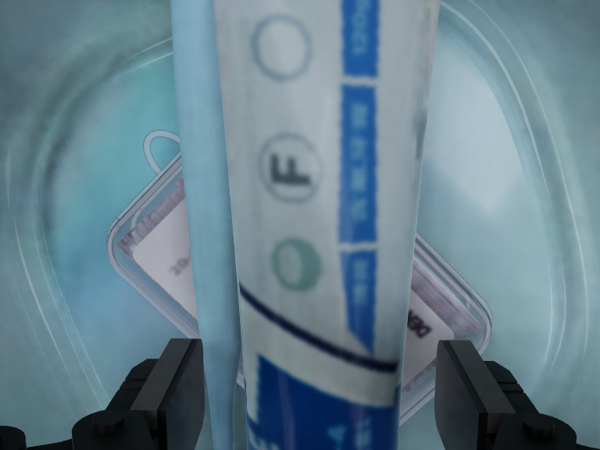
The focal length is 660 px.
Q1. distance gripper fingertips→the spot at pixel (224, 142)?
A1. Approximately 0.061 metres.

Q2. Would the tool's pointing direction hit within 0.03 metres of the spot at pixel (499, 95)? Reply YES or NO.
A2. NO.

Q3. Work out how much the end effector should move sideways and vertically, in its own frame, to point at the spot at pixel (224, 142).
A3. Left 0.023 metres, up 0.054 metres.

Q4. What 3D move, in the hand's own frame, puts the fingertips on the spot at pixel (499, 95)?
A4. Right 0.051 metres, up 0.064 metres, forward 0.049 metres.

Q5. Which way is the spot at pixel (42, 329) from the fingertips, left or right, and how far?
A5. Left 0.085 metres.

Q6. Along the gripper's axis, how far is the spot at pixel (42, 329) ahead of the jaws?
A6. Approximately 0.049 metres.

